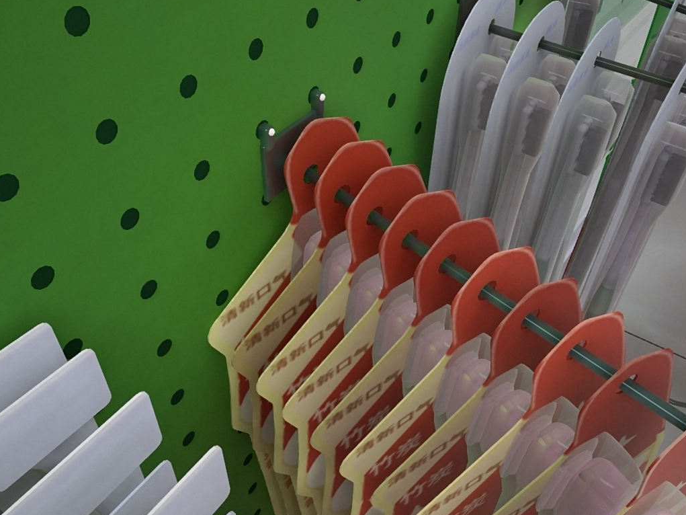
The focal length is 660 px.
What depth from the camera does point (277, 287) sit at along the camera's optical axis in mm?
229

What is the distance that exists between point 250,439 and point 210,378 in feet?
0.187

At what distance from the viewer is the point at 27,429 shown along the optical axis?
0.426ft

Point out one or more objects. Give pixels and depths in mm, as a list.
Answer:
- pack [46, 499]: 115 mm

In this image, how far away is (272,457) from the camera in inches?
10.55

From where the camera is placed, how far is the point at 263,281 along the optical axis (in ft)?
0.725

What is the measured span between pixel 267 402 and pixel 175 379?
0.042 m

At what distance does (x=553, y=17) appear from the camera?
0.273 metres

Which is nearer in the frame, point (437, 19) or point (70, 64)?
point (70, 64)

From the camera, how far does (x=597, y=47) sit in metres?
0.255

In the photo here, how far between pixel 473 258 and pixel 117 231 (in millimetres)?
99

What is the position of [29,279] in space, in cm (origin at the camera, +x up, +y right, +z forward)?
(-0.5, -6.8, 14.6)

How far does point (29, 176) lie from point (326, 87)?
105 millimetres

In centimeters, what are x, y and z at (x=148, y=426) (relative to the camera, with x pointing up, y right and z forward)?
(-3.3, -3.9, 13.2)

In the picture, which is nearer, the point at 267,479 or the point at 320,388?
the point at 320,388

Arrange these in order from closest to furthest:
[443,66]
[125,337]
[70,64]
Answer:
[70,64] < [125,337] < [443,66]

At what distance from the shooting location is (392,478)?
0.187 metres

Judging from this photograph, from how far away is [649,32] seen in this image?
841 mm
